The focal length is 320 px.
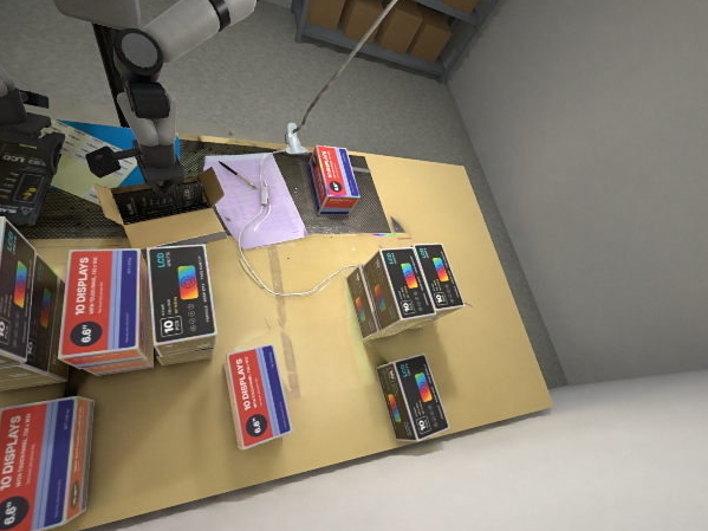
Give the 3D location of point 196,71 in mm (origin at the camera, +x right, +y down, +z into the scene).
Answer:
(-969, -1194, 2002)

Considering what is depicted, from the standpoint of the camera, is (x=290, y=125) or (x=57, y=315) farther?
(x=290, y=125)

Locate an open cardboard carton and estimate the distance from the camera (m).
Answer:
(199, 224), 0.696 m

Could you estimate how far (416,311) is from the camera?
72.1cm

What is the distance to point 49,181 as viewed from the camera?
2.033ft

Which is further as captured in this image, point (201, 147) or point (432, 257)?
point (201, 147)

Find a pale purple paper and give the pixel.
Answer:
[273,221]

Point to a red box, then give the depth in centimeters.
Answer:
(36, 471), 45.8 centimeters

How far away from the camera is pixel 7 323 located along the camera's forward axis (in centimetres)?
39.8

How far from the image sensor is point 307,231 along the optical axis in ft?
3.03

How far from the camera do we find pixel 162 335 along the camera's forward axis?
508 mm

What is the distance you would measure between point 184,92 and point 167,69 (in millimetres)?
194

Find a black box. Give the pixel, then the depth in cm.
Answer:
(186, 286), 55.3 cm

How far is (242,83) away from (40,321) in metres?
2.07

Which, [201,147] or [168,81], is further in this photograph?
[168,81]

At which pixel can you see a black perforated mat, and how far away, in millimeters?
[374, 222], 1034 millimeters

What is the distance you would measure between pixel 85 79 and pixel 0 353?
6.416 feet

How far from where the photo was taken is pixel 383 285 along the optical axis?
0.75 m

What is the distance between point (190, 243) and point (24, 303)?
0.26 m

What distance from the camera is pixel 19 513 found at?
0.43m

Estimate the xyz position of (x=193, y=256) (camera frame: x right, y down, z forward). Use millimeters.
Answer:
(-289, -16, 580)

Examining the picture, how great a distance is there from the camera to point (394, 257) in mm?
762
